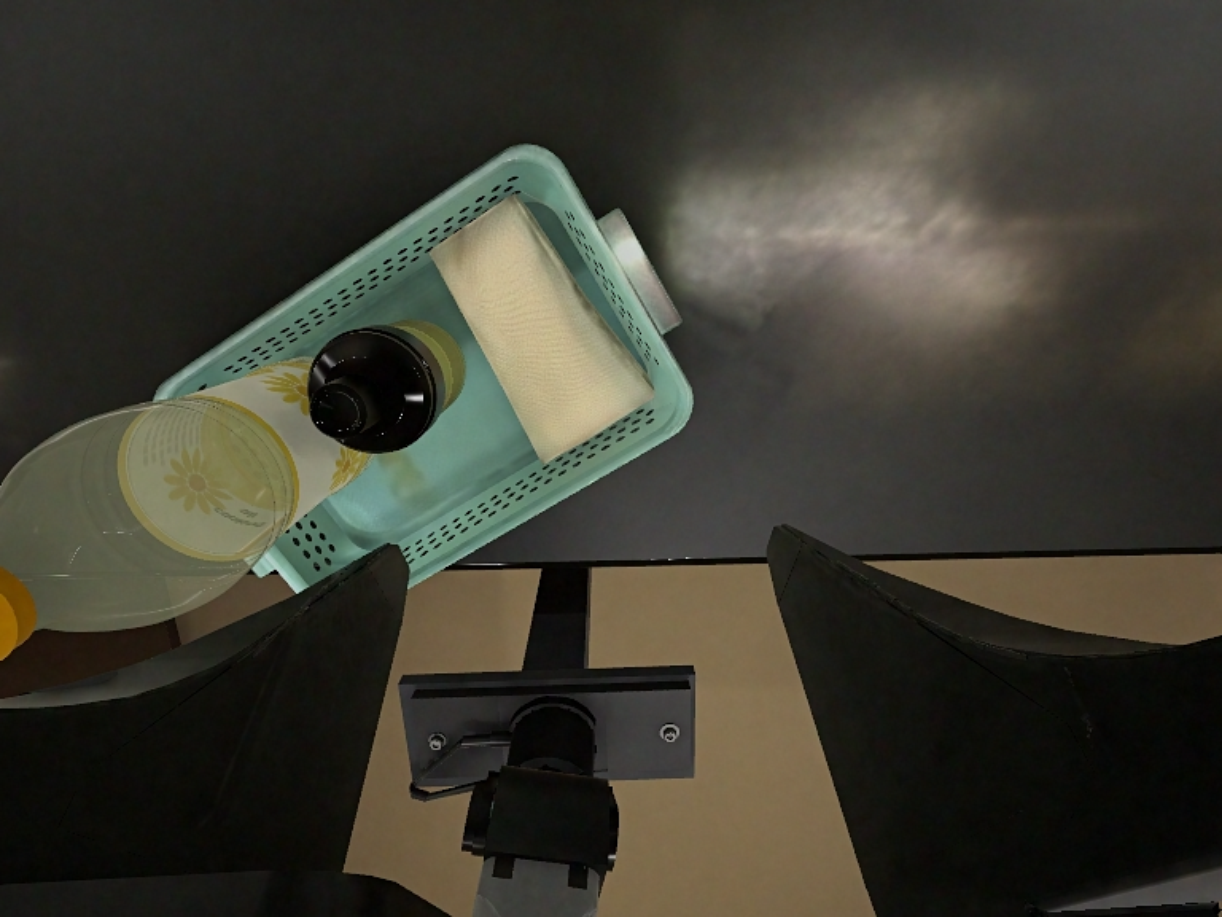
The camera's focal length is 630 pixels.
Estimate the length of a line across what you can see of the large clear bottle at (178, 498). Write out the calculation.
True size ≈ 8.3 cm
Edges: (150, 401), (209, 601)
Apparent size = sqrt((209 - 150)^2 + (601 - 401)^2) = 209 px
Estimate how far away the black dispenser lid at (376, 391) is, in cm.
31.7
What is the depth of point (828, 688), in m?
0.121
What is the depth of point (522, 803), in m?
0.358
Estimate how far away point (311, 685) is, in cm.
10.4
